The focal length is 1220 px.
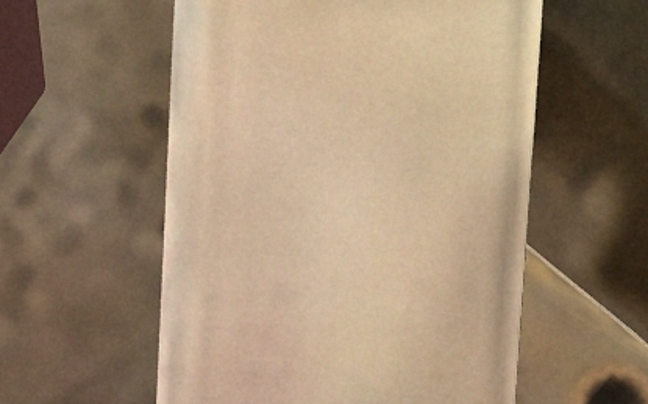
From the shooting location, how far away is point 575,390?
198 mm

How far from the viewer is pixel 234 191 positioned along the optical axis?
0.472 ft

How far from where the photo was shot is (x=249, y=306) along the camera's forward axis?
0.477 ft

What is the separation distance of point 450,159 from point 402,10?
1.8cm

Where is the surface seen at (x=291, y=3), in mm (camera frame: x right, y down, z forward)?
(-4, -23, 141)

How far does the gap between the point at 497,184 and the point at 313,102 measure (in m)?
0.024

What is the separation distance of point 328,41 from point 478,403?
0.153 feet

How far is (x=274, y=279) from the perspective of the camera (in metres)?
0.145

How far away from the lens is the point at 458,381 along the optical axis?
145mm

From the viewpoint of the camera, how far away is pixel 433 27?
141mm

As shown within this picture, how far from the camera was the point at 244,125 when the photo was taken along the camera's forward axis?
0.143 meters

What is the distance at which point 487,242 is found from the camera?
5.65 inches

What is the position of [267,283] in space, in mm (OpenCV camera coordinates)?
(-7, 10, 145)

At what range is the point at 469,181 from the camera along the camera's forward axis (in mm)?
143

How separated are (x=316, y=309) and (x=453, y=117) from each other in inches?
1.10

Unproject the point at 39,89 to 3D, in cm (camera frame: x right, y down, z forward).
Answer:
(-2.8, -1.1, 12.1)

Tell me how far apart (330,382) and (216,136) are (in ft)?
0.106
